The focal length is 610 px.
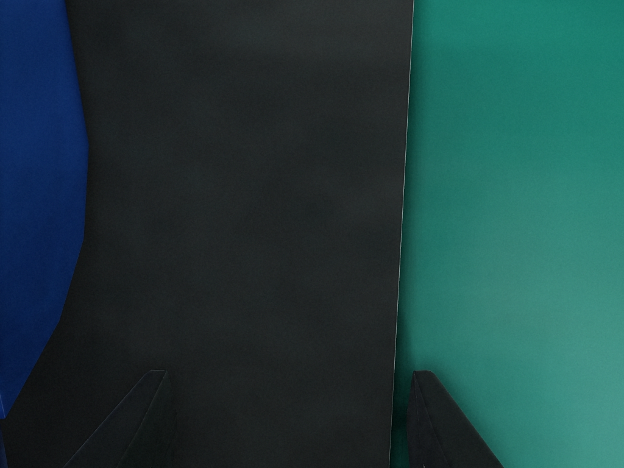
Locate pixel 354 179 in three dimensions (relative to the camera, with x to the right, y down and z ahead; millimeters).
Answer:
(7, -9, 105)

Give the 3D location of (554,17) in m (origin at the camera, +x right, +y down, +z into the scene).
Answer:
(0.040, -0.036, 0.100)

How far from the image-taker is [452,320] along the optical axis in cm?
10.7

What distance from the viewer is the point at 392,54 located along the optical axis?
10.2cm

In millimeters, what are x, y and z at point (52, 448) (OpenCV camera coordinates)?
(-51, 42, 120)

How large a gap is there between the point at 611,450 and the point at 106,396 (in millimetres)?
91

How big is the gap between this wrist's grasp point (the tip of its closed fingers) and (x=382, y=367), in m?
0.016

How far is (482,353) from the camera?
10.6 centimetres

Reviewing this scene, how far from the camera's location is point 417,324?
0.108 m

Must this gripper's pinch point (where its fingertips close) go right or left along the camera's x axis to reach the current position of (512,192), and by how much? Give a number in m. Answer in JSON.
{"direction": "right", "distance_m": 0.038}

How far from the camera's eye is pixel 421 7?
0.104 metres

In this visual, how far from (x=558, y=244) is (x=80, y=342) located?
8.9 centimetres

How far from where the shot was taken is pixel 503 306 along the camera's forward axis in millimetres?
105

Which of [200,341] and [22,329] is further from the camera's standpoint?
[200,341]

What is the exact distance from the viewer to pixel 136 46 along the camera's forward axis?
0.363ft

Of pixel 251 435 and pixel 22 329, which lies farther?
pixel 251 435

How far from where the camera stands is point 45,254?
0.316ft

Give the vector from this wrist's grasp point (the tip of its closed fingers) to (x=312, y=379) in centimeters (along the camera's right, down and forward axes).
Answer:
(0.4, -0.2, 0.4)

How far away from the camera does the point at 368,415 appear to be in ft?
0.351

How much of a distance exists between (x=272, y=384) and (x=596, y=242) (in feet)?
0.199

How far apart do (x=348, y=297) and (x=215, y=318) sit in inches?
0.98

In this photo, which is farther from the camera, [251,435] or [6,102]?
[251,435]

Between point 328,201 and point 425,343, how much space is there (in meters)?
0.031
